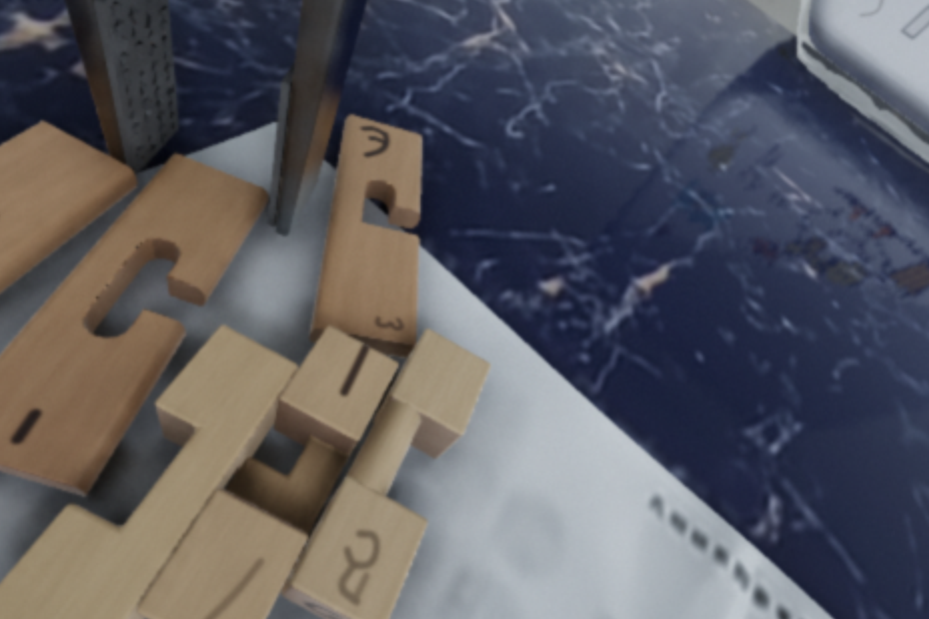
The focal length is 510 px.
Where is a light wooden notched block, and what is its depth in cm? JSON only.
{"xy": [385, 165], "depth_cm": 17.5}
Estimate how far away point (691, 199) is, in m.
0.253
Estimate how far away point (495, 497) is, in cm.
13.5
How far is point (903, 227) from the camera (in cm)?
31.8
